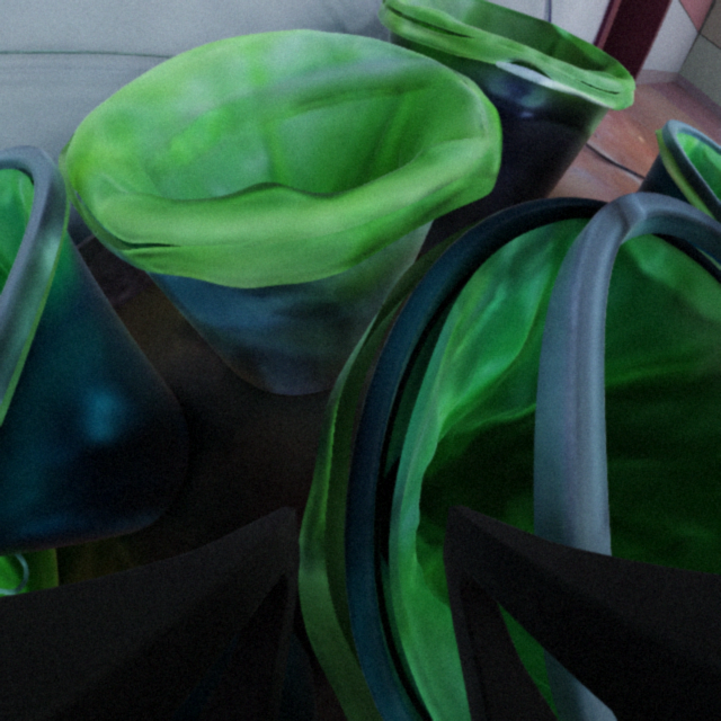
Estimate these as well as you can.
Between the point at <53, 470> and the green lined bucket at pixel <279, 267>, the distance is fifteen centimetres.
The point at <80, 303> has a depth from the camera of fifteen centimetres.
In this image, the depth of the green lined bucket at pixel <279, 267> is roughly thirteen centimetres.
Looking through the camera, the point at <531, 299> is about fourteen centimetres away.
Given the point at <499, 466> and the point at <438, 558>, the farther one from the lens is the point at <499, 466>.
